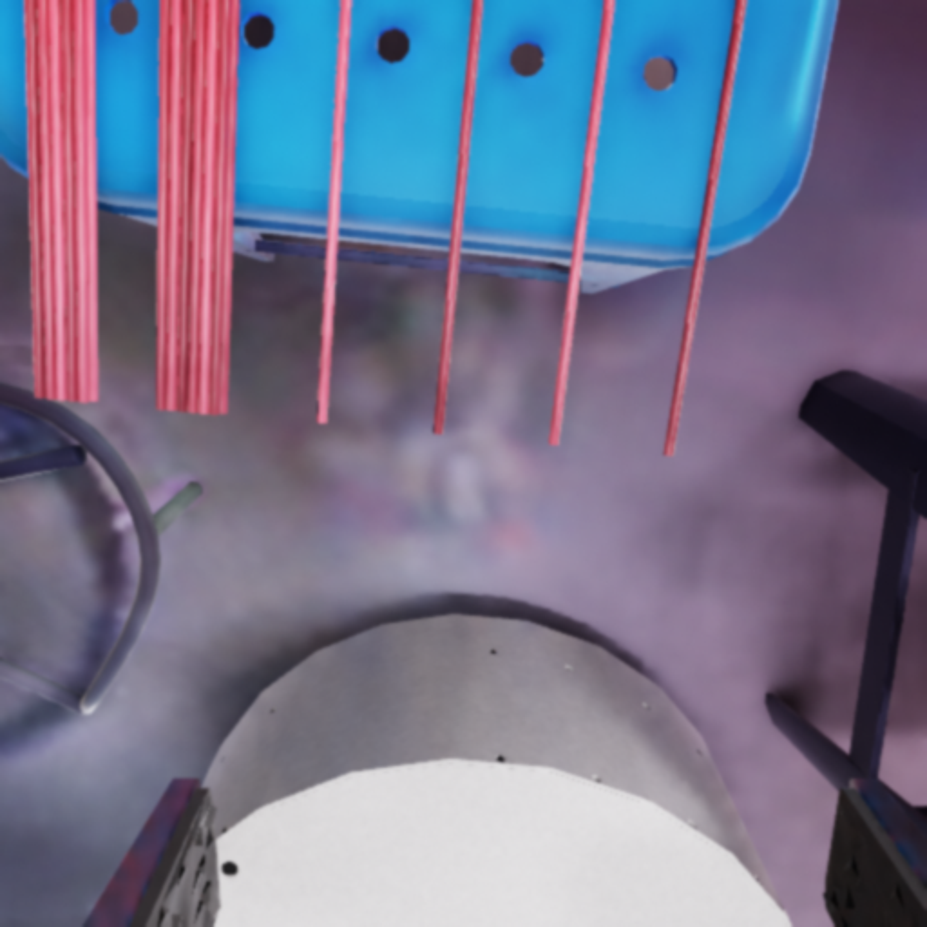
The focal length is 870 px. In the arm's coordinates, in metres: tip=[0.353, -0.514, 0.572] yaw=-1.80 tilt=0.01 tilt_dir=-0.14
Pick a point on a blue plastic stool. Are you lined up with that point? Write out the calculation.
Blue plastic stool: at (634, 221)
Where the gripper would land: (474, 348)
Gap right in the picture ≈ 0.046 m
Gap up in the picture ≈ 0.098 m
Picture right, in the arm's axes = (cos(yaw), sin(yaw)) = (cos(-1.80), sin(-1.80)) = (-0.227, -0.974)
Picture up, in the arm's axes = (-sin(yaw), cos(yaw)) = (0.974, -0.227)
Move = gap right * picture right + gap up * picture up = 0.046 * (-0.227, -0.974) + 0.098 * (0.974, -0.227) = (0.085, -0.067) m
Goal = tip + move = (0.353, -0.514) + (0.085, -0.067) = (0.438, -0.581) m
Distance to move = sqrt(0.085^2 + (-0.067)^2) = 0.108 m
Lined up (within 0.02 m)? 0.108 >= 0.02, so no
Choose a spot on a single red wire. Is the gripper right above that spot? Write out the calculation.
Single red wire: at (714, 169)
Where the gripper would land: (474, 348)
Gap right in the picture ≈ 0.069 m
Gap up in the picture ≈ 0.114 m
Picture right, in the arm's axes = (cos(yaw), sin(yaw)) = (cos(-1.80), sin(-1.80)) = (-0.227, -0.974)
Picture up, in the arm's axes = (-sin(yaw), cos(yaw)) = (0.974, -0.227)
Move = gap right * picture right + gap up * picture up = 0.069 * (-0.227, -0.974) + 0.114 * (0.974, -0.227) = (0.095, -0.093) m
Goal = tip + move = (0.353, -0.514) + (0.095, -0.093) = (0.448, -0.607) m
Distance to move = sqrt(0.095^2 + (-0.093)^2) = 0.133 m
Lined up (within 0.02 m)? 0.133 >= 0.02, so no
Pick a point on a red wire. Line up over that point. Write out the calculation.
Red wire: at (600, 69)
Where the gripper would land: (474, 348)
Gap right in the picture ≈ 0.031 m
Gap up in the picture ≈ 0.143 m
Picture right, in the arm's axes = (cos(yaw), sin(yaw)) = (cos(-1.80), sin(-1.80)) = (-0.227, -0.974)
Picture up, in the arm's axes = (-sin(yaw), cos(yaw)) = (0.974, -0.227)
Move = gap right * picture right + gap up * picture up = 0.031 * (-0.227, -0.974) + 0.143 * (0.974, -0.227) = (0.132, -0.063) m
Goal = tip + move = (0.353, -0.514) + (0.132, -0.063) = (0.485, -0.577) m
Distance to move = sqrt(0.132^2 + (-0.063)^2) = 0.146 m
Lined up already (within 0.02 m)? 0.146 >= 0.02, so no
